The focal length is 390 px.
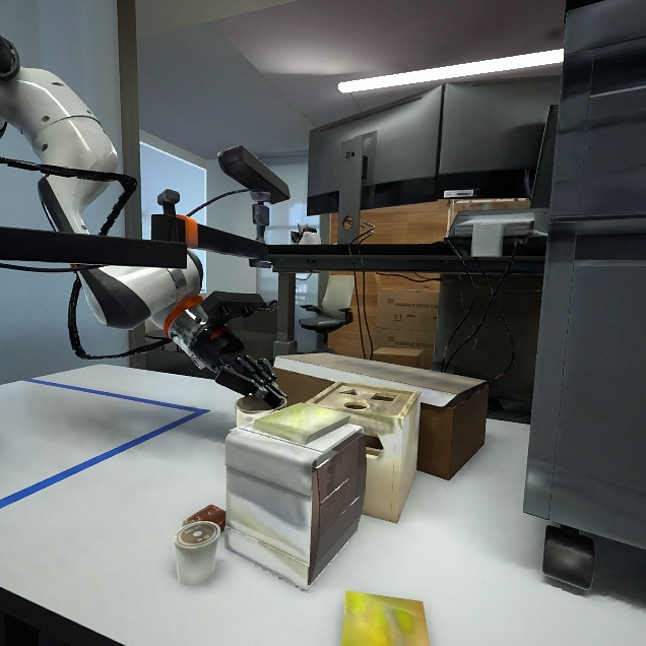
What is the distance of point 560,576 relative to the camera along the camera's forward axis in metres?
0.409

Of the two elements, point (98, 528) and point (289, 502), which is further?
point (98, 528)

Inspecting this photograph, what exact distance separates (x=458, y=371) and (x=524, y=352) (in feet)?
0.931

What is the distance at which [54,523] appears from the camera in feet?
1.619

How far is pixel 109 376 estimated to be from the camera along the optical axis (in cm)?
120.7

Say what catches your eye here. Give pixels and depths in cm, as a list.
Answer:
- small white cup (187, 540): 39.8 cm
- box (298, 502): 39.4 cm

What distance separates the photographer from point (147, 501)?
54.9cm

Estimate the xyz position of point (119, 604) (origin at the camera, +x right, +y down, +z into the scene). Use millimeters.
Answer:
(-194, 269, 376)

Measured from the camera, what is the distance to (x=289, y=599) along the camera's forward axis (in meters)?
0.388

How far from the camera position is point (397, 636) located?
33.7 centimetres

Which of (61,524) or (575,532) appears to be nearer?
(575,532)

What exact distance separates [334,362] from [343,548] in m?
0.425

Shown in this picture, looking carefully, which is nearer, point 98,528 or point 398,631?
point 398,631

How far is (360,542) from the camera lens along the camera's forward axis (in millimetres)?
476

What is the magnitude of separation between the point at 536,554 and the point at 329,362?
48.4cm

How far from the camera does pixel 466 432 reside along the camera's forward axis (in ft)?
2.235

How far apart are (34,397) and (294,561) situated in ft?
2.959

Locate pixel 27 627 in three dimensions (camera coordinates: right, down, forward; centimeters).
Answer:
(-78.1, 80.6, 104.4)
